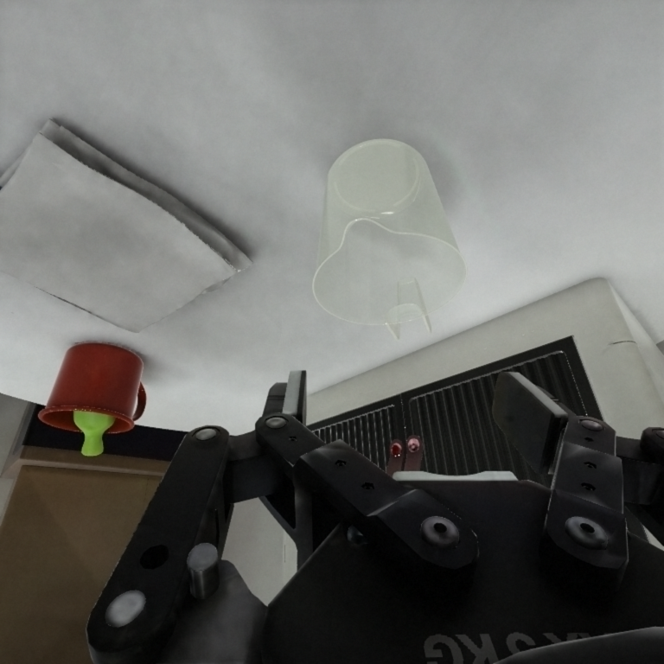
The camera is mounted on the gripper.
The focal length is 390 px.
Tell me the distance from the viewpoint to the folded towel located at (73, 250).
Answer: Roughly 10.9 inches
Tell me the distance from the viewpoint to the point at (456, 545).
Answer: Roughly 2.5 inches
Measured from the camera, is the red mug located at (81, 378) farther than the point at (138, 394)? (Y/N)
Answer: N
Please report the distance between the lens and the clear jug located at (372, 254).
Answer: Roughly 10.5 inches
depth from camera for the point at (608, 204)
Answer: Roughly 10.9 inches
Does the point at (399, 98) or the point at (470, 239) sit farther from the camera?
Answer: The point at (470, 239)
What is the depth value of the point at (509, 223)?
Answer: Roughly 11.5 inches
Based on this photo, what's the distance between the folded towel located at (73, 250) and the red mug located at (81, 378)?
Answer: Roughly 7.3 inches
